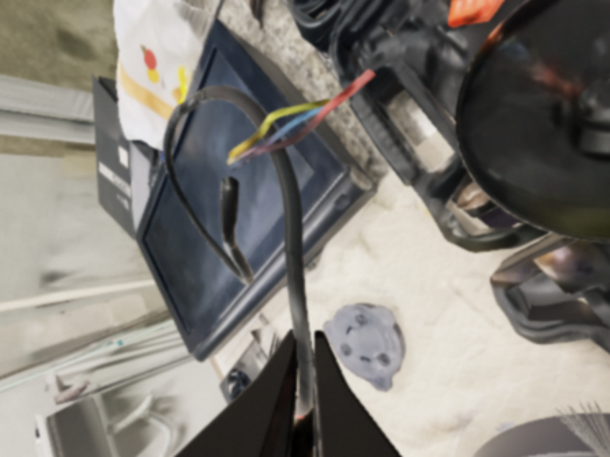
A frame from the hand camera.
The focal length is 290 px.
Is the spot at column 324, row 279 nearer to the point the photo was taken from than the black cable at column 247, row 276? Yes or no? no
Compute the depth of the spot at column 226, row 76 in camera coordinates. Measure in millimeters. 385
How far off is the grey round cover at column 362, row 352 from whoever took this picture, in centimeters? 33.4
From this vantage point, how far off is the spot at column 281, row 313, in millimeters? 445
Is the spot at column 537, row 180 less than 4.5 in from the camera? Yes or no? no
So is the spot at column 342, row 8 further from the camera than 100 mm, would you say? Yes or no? yes
